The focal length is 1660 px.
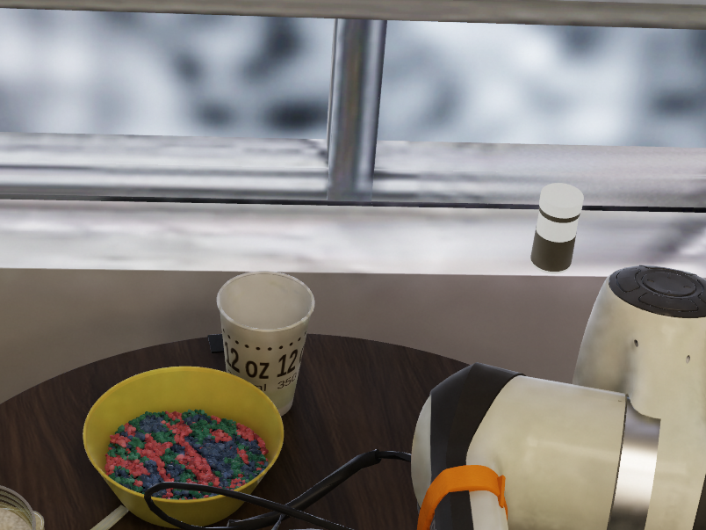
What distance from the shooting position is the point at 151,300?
2107mm

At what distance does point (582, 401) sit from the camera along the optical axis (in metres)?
0.913

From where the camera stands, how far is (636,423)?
0.901m

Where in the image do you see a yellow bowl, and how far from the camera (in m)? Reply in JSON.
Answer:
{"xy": [136, 400], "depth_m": 1.527}

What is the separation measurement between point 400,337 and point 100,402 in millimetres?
735

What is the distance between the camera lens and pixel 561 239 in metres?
2.089

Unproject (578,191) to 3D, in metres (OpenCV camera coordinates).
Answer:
(0.283, -0.093, 2.088)

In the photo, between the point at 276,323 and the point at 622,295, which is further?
the point at 276,323

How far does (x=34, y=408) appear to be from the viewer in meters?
1.575

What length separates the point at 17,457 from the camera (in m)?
1.521

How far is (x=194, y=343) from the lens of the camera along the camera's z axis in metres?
1.667

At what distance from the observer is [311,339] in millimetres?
1683

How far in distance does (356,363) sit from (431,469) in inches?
30.55

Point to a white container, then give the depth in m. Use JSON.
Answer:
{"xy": [249, 324], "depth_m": 1.594}

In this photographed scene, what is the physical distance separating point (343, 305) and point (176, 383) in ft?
2.011

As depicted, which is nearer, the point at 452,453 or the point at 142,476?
the point at 452,453

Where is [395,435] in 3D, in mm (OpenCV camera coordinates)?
(41, 162, 1578)

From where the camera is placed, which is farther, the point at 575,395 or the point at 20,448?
the point at 20,448

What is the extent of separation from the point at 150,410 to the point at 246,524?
0.465m
